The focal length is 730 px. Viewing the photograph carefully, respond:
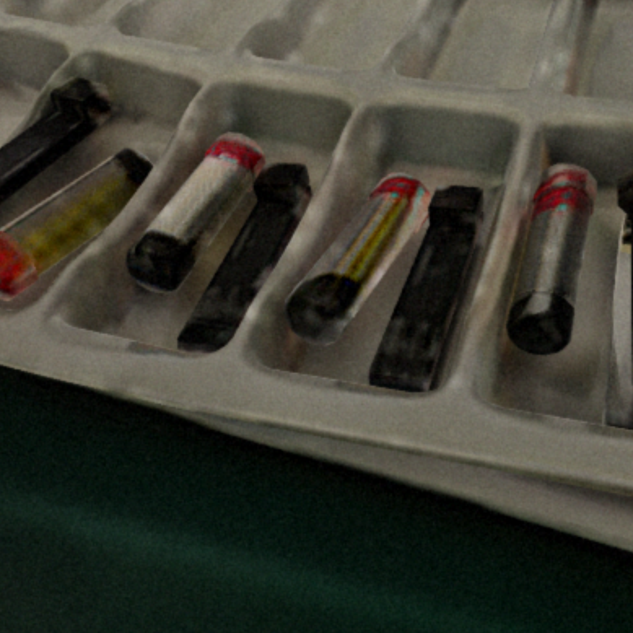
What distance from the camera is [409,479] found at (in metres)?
0.166

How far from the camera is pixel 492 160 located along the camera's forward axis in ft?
0.707

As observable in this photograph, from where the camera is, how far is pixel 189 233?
0.193 metres

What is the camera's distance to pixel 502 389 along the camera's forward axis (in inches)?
6.73

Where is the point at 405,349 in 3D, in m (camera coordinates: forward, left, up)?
(0.160, -0.020, -0.007)

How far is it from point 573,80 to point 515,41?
0.104 feet

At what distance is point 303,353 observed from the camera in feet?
0.614

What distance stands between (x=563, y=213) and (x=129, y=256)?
111mm

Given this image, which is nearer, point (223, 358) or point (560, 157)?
point (223, 358)

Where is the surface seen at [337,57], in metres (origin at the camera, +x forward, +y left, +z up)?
(0.267, -0.008, 0.095)

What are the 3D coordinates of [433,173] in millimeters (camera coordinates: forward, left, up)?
(223, -36, 44)

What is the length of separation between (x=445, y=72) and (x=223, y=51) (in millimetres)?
78

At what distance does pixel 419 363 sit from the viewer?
0.511 ft

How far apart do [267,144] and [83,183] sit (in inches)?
2.34

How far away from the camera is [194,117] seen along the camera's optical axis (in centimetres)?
22.0

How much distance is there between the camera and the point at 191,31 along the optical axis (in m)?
0.285

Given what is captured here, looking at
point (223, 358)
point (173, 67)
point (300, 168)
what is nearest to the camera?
point (223, 358)

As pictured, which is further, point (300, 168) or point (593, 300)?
point (300, 168)

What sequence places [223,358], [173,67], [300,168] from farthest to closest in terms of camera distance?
1. [173,67]
2. [300,168]
3. [223,358]

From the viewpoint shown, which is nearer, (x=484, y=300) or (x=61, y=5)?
(x=484, y=300)

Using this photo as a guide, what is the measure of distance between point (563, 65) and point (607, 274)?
3.36 inches

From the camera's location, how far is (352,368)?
18.3 cm

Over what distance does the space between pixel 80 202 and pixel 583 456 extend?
5.77 inches
